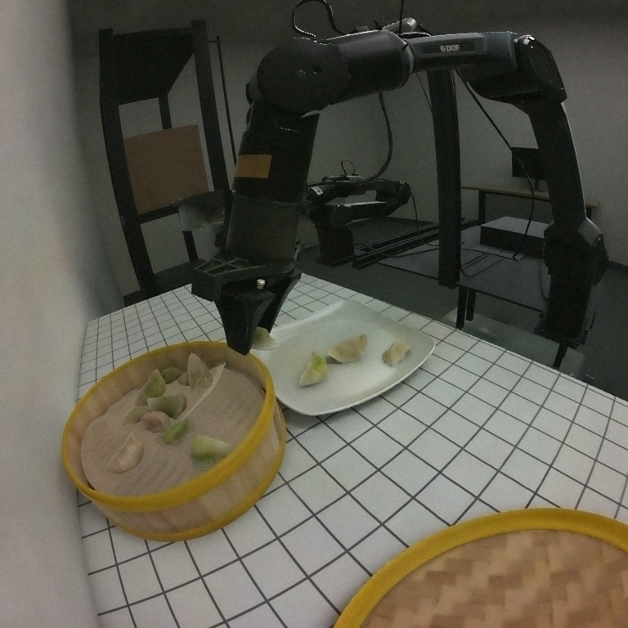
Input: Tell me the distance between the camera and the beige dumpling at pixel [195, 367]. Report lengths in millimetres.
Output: 385
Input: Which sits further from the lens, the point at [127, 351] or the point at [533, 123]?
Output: point at [127, 351]
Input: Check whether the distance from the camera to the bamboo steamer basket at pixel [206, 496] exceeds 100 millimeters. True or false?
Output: True.
